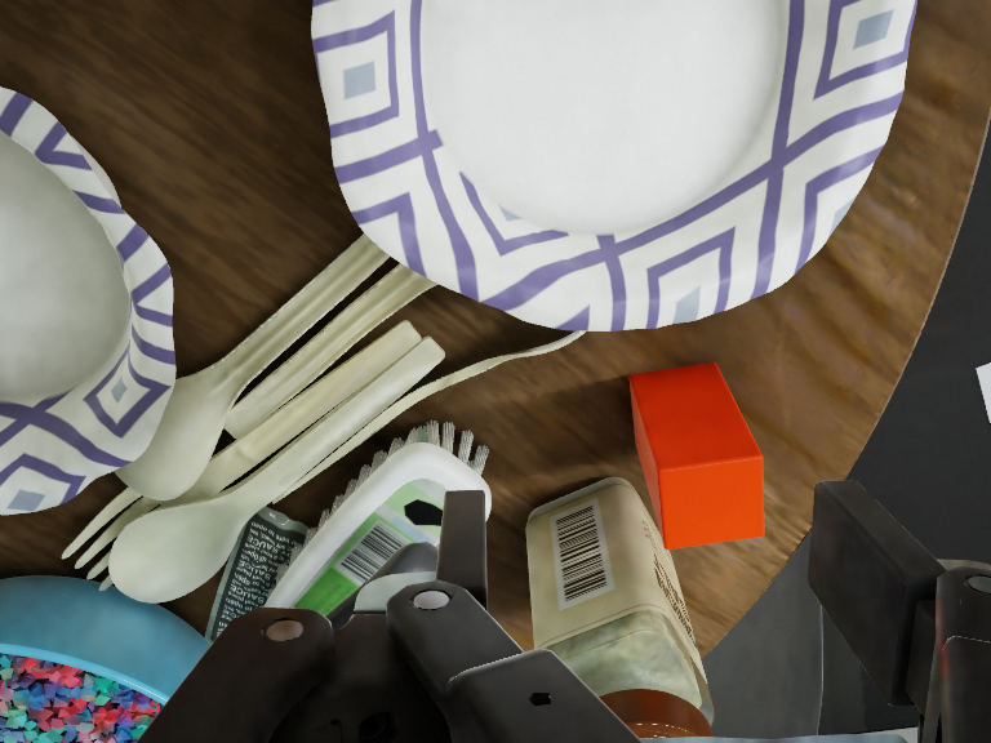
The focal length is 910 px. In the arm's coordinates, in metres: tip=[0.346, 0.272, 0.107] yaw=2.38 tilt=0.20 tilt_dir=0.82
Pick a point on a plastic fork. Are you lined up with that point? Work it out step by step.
Plastic fork: pixel (461, 376)
Going straight down, the gripper lands at: (592, 328)
Error right in the picture ≈ -0.037 m
Error up in the picture ≈ -0.034 m
Picture right, in the arm's axes = (cos(yaw), sin(yaw)) = (cos(2.38), sin(2.38)) = (-0.724, 0.690)
Picture up, in the arm's axes = (-sin(yaw), cos(yaw)) = (-0.690, -0.724)
Move = error right × picture right + error up × picture up = -0.037 × (-0.724, 0.690) + (-0.034) × (-0.690, -0.724) = (0.050, -0.001) m
Target = tip + move = (0.346, 0.272) + (0.050, -0.001) = (0.396, 0.271) m
Length of the move = √(0.050² + (-0.001)²) = 0.050 m
Lined up (within 0.02 m)? 0.050 ≥ 0.02, so no
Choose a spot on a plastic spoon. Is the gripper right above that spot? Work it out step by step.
Plastic spoon: pixel (201, 409)
Going straight down, the gripper lands at: (592, 328)
Error right in the picture ≈ -0.123 m
Error up in the picture ≈ -0.044 m
Picture right, in the arm's axes = (cos(yaw), sin(yaw)) = (cos(2.38), sin(2.38)) = (-0.724, 0.690)
Picture up, in the arm's axes = (-sin(yaw), cos(yaw)) = (-0.690, -0.724)
Move = error right × picture right + error up × picture up = -0.123 × (-0.724, 0.690) + (-0.044) × (-0.690, -0.724) = (0.119, -0.053) m
Target = tip + move = (0.346, 0.272) + (0.119, -0.053) = (0.465, 0.219) m
Length of the move = √(0.119² + (-0.053)²) = 0.130 m
Lined up (within 0.02 m)? 0.130 ≥ 0.02, so no
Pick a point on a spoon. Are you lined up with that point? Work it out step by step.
Spoon: pixel (164, 569)
Going straight down, the gripper lands at: (592, 328)
Error right in the picture ≈ -0.148 m
Error up in the picture ≈ -0.112 m
Picture right, in the arm's axes = (cos(yaw), sin(yaw)) = (cos(2.38), sin(2.38)) = (-0.724, 0.690)
Picture up, in the arm's axes = (-sin(yaw), cos(yaw)) = (-0.690, -0.724)
Move = error right × picture right + error up × picture up = -0.148 × (-0.724, 0.690) + (-0.112) × (-0.690, -0.724) = (0.184, -0.021) m
Target = tip + move = (0.346, 0.272) + (0.184, -0.021) = (0.530, 0.251) m
Length of the move = √(0.184² + (-0.021)²) = 0.185 m
Lined up (within 0.02 m)? 0.185 ≥ 0.02, so no
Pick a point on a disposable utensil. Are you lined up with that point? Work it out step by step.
Disposable utensil: pixel (298, 417)
Going straight down, the gripper lands at: (592, 328)
Error right in the picture ≈ -0.092 m
Error up in the picture ≈ -0.049 m
Picture right, in the arm's axes = (cos(yaw), sin(yaw)) = (cos(2.38), sin(2.38)) = (-0.724, 0.690)
Picture up, in the arm's axes = (-sin(yaw), cos(yaw)) = (-0.690, -0.724)
Move = error right × picture right + error up × picture up = -0.092 × (-0.724, 0.690) + (-0.049) × (-0.690, -0.724) = (0.100, -0.028) m
Target = tip + move = (0.346, 0.272) + (0.100, -0.028) = (0.446, 0.244) m
Length of the move = √(0.100² + (-0.028)²) = 0.104 m
Lined up (within 0.02 m)? 0.104 ≥ 0.02, so no
